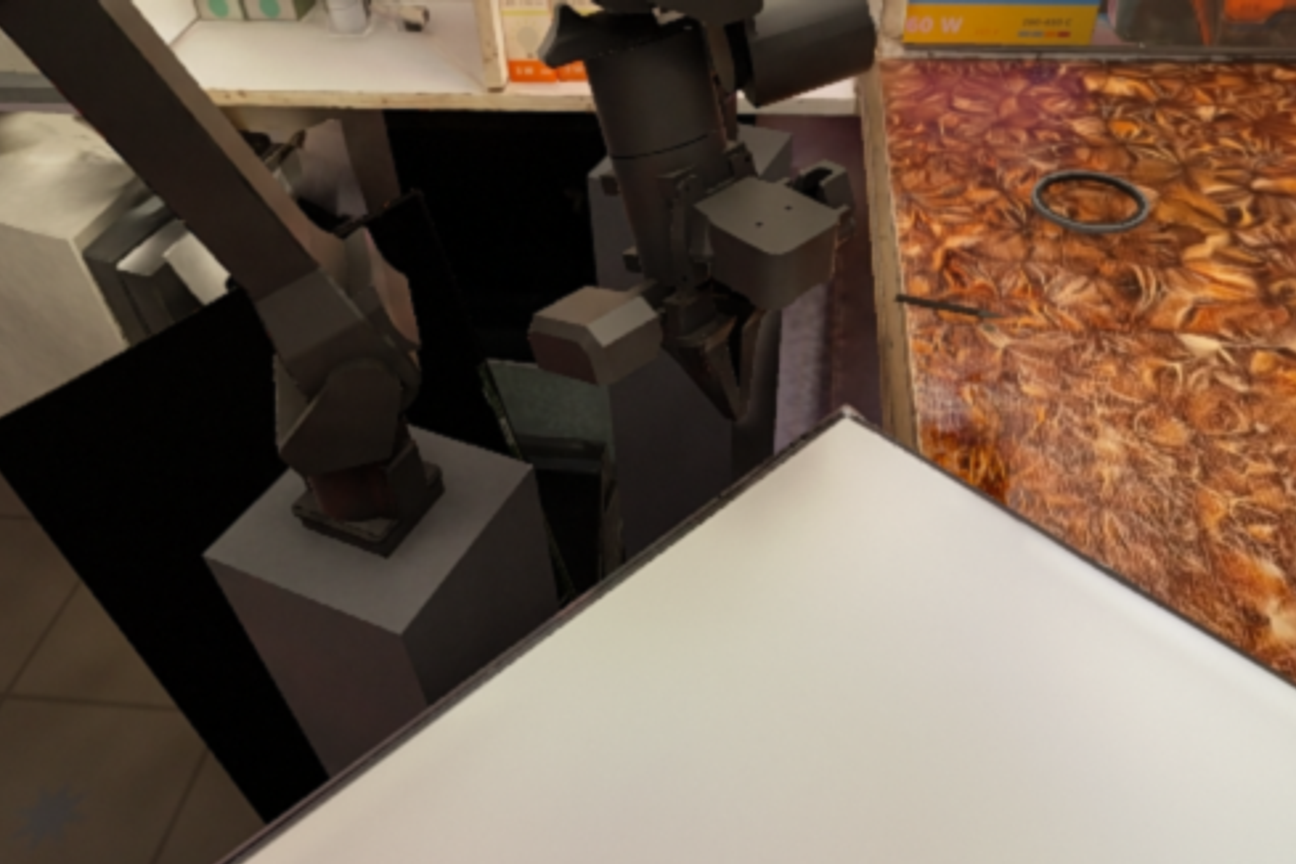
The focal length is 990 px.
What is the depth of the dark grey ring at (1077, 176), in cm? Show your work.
Physical span ~ 9.3 cm
Edge pixels: (1031, 201), (1149, 201)
Apparent span = 1149 - 1031 = 118 px
Distance from the camera = focal length * physical span / apparent span = 990 * 9.3 / 118 = 78.0 cm
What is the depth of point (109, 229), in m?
1.240
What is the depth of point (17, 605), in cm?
197.9
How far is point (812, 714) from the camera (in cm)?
42.5
